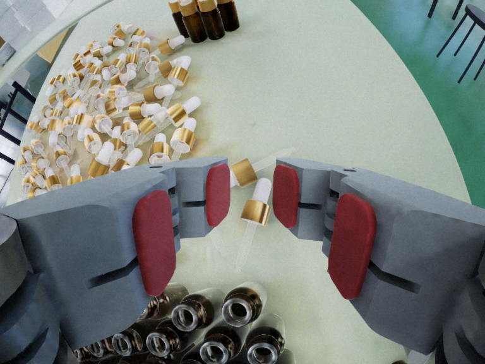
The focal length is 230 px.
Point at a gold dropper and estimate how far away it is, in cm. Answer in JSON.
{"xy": [88, 120], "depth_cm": 22.8}
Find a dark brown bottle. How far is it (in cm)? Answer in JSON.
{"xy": [204, 302], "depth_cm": 12.2}
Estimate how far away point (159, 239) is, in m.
0.063
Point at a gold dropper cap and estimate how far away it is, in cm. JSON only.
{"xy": [256, 213], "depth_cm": 15.9}
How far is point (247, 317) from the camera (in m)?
0.102
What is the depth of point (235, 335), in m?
0.113
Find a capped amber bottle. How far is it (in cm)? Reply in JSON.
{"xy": [193, 22], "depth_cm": 23.1}
